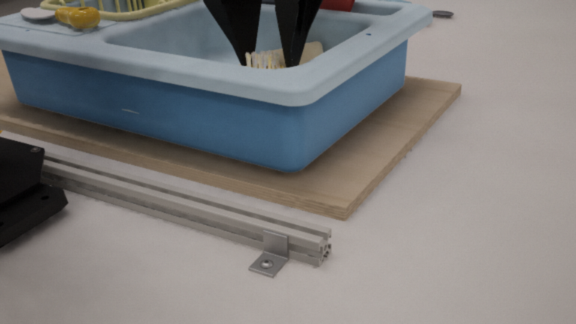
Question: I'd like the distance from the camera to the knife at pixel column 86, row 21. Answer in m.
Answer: 0.546 meters

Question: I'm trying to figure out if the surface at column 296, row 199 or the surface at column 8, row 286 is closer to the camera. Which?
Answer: The surface at column 8, row 286

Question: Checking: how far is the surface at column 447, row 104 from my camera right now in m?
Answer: 0.613 meters

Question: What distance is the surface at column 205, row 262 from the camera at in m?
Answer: 0.397 meters

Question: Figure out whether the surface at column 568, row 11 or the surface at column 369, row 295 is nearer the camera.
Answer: The surface at column 369, row 295

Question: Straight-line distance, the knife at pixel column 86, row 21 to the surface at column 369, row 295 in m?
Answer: 0.363 meters

